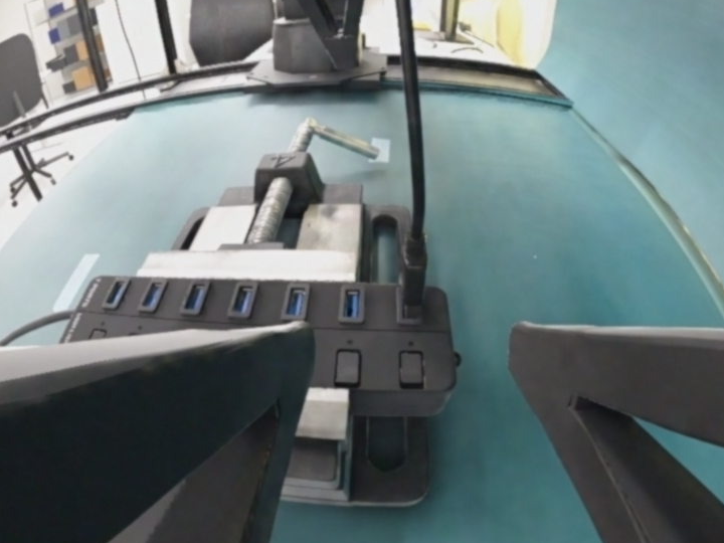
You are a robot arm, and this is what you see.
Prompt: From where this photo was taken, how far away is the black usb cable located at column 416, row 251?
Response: about 11.1 centimeters

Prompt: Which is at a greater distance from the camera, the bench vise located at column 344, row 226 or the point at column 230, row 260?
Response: the bench vise located at column 344, row 226

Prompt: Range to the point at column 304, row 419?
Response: about 10.3 centimeters

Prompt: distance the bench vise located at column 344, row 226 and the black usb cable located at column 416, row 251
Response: about 10.1 centimeters

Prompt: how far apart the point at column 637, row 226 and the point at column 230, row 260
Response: about 32.2 centimeters

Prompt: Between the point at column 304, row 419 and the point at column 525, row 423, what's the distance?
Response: about 11.1 centimeters

